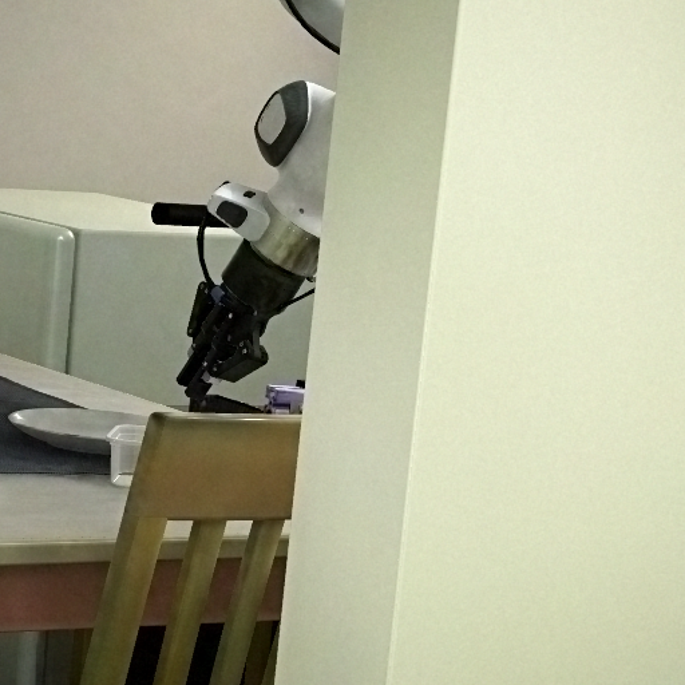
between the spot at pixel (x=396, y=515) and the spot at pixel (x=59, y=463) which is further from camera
the spot at pixel (x=59, y=463)
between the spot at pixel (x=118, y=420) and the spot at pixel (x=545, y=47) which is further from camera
the spot at pixel (x=118, y=420)
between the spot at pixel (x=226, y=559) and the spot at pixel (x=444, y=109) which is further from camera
the spot at pixel (x=226, y=559)
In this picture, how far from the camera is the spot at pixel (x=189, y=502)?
260cm
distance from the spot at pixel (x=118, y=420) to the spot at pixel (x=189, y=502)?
74cm
